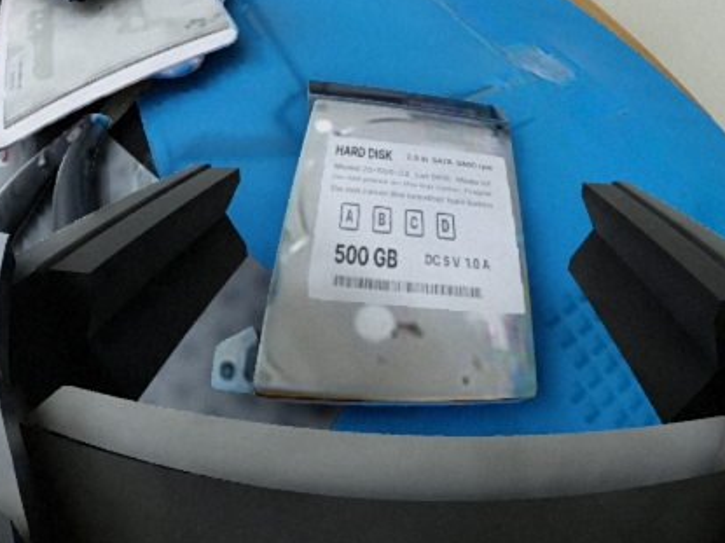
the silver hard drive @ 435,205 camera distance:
14 cm
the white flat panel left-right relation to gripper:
Left
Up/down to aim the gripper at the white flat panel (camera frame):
Up
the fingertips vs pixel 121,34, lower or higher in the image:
Lower
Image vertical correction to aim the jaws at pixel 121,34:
Up
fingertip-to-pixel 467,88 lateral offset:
2 cm to the right
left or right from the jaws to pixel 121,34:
Left
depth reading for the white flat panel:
14 cm
